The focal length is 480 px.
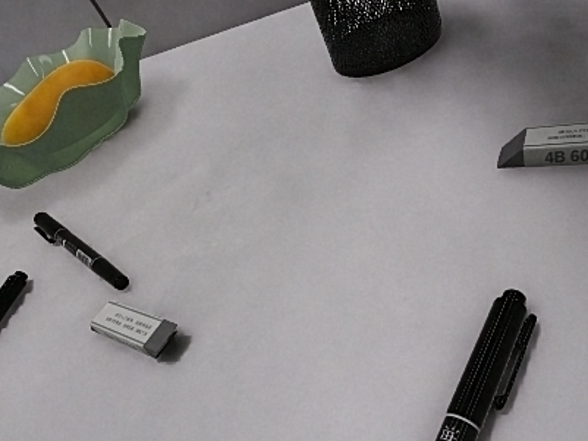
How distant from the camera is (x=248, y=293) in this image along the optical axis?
22.6 cm

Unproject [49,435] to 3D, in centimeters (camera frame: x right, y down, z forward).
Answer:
(-10.9, 9.6, 21.0)

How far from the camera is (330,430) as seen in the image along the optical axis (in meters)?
0.160

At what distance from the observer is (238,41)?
0.495 m

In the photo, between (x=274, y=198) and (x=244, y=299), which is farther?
(x=274, y=198)

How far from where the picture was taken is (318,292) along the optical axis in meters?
0.209

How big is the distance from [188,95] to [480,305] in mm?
344

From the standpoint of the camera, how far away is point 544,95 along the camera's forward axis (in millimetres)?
245

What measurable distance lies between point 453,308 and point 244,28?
1.393 feet

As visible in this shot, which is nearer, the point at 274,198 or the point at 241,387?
the point at 241,387

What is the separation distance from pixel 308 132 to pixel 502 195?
13.9 cm

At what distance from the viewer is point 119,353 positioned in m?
0.231

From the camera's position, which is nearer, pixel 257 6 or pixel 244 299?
pixel 244 299

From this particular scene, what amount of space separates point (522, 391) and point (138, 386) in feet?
0.514

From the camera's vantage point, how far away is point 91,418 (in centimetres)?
20.8

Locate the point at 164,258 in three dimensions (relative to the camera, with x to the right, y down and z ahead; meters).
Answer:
(-0.072, 0.023, 0.274)

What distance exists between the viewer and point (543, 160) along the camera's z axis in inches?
8.15
